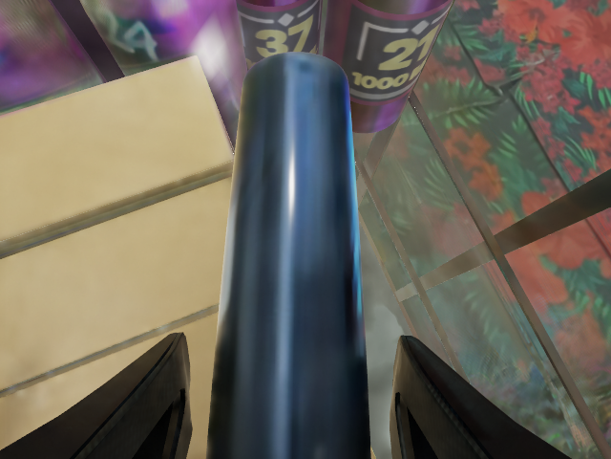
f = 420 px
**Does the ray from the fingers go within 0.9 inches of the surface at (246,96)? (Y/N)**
N

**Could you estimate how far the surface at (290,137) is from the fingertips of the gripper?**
5.0 centimetres

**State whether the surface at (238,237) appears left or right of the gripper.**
Left

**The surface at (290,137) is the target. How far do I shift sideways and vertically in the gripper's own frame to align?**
Right 0.1 centimetres, then up 4.6 centimetres

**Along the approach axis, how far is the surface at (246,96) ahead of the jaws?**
3.4 centimetres

